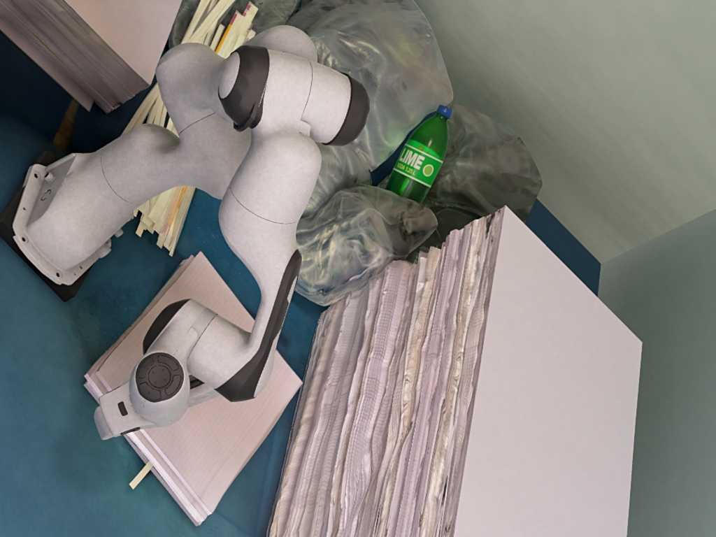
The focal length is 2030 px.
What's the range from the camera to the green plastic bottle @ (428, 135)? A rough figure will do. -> 13 feet.
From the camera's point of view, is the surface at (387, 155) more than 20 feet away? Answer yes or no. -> No.
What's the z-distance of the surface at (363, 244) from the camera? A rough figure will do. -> 12 feet.
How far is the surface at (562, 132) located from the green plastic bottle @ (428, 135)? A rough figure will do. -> 2 feet.
